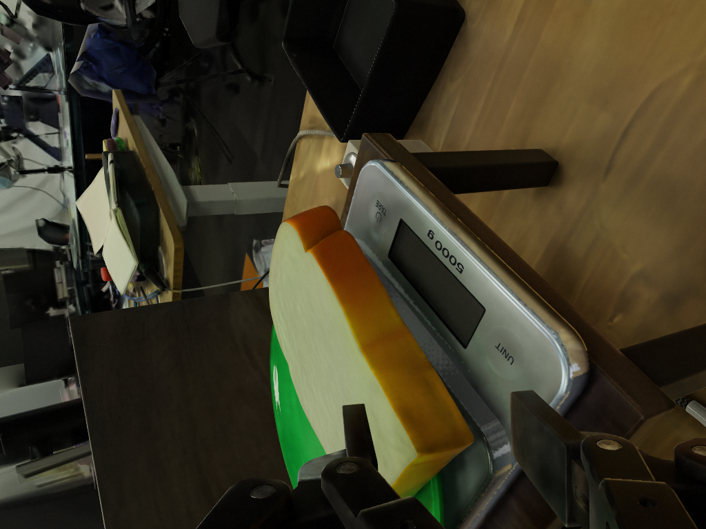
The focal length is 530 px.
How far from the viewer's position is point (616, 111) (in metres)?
0.319

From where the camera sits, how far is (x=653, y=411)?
17.6 cm

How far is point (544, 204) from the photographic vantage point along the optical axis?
37.2cm

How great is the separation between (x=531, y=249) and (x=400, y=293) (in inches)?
6.82

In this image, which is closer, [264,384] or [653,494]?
[653,494]

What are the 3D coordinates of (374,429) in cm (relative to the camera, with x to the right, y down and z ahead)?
(0.8, 6.2, 20.0)

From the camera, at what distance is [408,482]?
0.197 meters

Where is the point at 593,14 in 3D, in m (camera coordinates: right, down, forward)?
(0.148, -0.154, 0.324)

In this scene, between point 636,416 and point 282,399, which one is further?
point 282,399

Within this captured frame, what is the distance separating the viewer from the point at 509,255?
23.2 cm

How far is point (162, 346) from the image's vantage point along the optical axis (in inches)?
23.16

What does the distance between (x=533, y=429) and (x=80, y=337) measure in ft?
1.803

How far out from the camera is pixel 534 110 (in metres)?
0.370

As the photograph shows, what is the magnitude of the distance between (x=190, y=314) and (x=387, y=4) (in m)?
0.405

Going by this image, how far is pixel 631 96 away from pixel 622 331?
14.3cm

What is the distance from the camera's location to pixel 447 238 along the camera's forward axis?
8.63 inches
